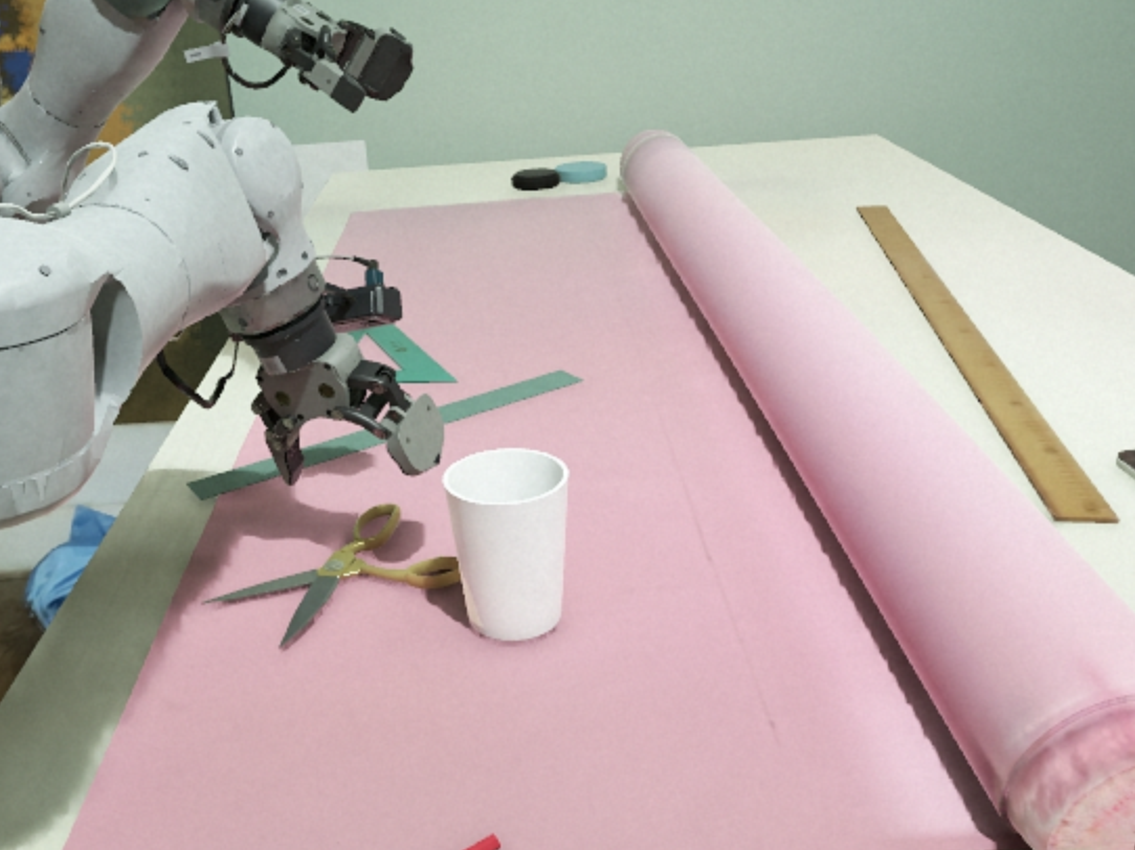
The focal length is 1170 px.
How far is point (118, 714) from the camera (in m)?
0.748
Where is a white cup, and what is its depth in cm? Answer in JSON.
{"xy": [501, 513], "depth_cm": 73.7}
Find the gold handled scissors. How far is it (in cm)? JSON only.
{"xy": [323, 585], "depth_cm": 85.6}
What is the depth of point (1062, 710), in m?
0.563
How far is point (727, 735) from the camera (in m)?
0.680
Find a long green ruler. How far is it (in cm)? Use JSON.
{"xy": [528, 388], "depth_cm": 119.9}
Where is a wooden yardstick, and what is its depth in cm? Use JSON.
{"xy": [989, 375], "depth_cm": 114.0}
